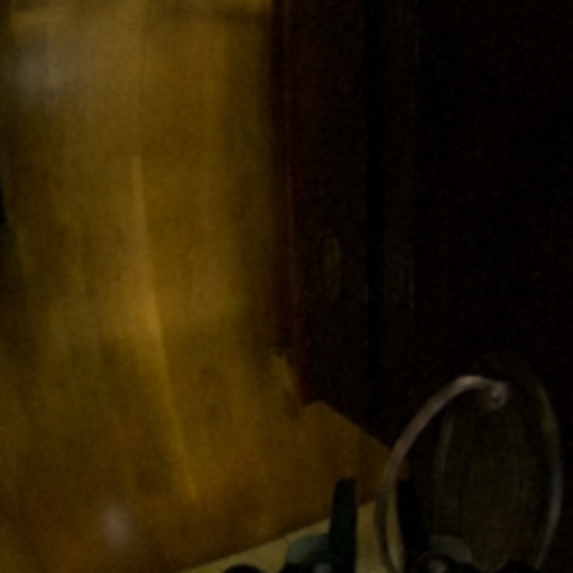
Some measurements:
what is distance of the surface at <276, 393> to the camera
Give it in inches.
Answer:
36.5 in
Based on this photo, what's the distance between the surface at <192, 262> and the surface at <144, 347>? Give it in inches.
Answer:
7.0 in
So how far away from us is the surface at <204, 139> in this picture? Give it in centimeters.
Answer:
78.0 cm
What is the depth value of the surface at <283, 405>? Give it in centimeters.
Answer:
93.8 cm
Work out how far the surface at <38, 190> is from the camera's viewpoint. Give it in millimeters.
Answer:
666 mm
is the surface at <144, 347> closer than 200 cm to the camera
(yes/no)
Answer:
yes
